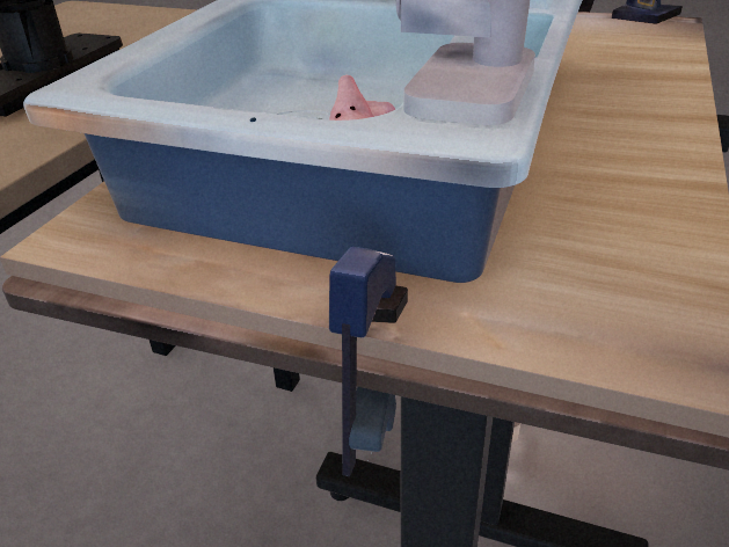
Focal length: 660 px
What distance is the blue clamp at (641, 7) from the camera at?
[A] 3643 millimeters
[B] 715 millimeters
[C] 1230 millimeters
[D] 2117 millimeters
[B]
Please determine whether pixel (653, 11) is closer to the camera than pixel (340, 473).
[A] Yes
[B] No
[A]
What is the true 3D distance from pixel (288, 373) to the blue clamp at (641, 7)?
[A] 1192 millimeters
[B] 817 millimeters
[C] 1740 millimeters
[B]
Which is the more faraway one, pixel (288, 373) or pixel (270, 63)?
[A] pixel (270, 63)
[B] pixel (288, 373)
[B]
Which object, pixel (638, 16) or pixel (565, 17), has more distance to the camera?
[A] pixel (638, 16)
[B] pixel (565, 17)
[A]
